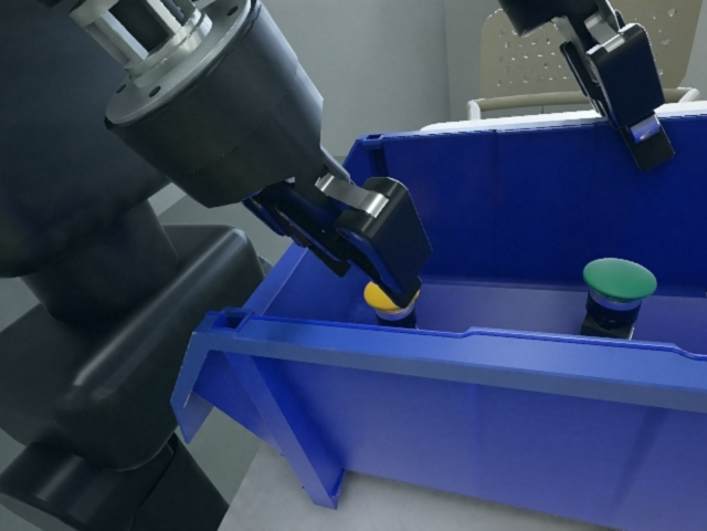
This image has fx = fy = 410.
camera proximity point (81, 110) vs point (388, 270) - point (388, 270)
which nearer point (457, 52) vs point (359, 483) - point (359, 483)
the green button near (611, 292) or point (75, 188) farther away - point (75, 188)
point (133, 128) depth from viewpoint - 13.9 centimeters
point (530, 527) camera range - 23.6 centimeters
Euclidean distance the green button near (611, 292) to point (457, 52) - 199.7 centimeters
